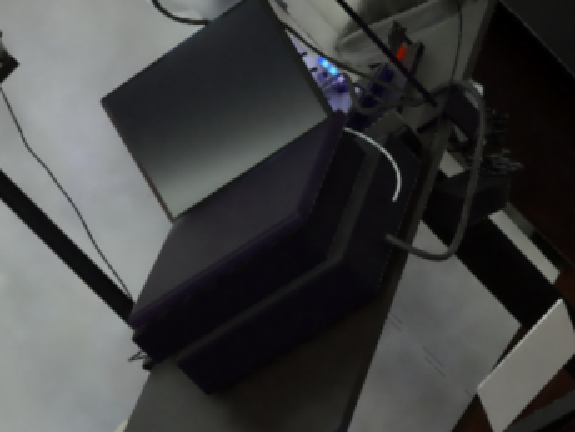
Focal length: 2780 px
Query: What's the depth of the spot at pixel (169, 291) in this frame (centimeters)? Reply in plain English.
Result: The spot at pixel (169, 291) appears at a camera distance of 429cm.
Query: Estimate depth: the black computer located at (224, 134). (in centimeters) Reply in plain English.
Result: The black computer located at (224, 134) has a depth from the camera of 445cm.
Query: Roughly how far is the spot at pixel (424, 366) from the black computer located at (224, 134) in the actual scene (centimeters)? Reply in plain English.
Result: The estimated distance from the black computer located at (224, 134) to the spot at pixel (424, 366) is 127cm.
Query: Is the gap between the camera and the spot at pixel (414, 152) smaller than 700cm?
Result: yes
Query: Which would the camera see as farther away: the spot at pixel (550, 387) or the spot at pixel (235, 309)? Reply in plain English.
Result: When the spot at pixel (550, 387) and the spot at pixel (235, 309) are compared by camera distance, the farther is the spot at pixel (550, 387).
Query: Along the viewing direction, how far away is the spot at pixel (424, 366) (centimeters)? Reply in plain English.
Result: In camera coordinates, the spot at pixel (424, 366) has a depth of 558cm.
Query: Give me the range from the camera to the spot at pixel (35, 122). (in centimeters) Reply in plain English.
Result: The spot at pixel (35, 122) is at a depth of 520cm.
